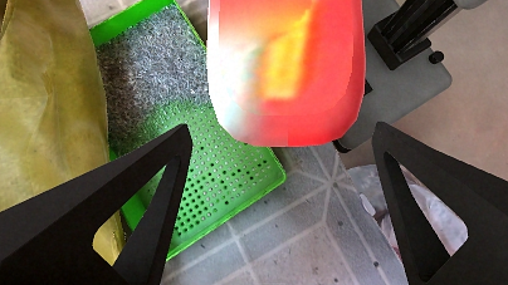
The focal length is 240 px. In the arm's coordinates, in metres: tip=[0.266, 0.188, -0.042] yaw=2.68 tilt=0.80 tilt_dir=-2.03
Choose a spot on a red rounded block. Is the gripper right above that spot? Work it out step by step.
Red rounded block: at (278, 11)
Where the gripper would land: (283, 132)
Offset right in the picture ≈ -0.002 m
Offset up in the picture ≈ 0.065 m
Picture right, in the arm's axes = (cos(yaw), sin(yaw)) = (cos(2.68), sin(2.68)) = (-0.895, 0.445)
Picture up, in the arm's axes = (-sin(yaw), cos(yaw)) = (-0.445, -0.895)
Move = offset right · picture right + offset up · picture up = -0.002 · (-0.895, 0.445) + 0.065 · (-0.445, -0.895) = (-0.027, -0.059) m
New position = tip + move = (0.266, 0.188) + (-0.027, -0.059) = (0.239, 0.129) m
Length of the move = √((-0.027)² + (-0.059)²) = 0.065 m
Lined up (within 0.02 m)? 0.065 ≥ 0.02, so no
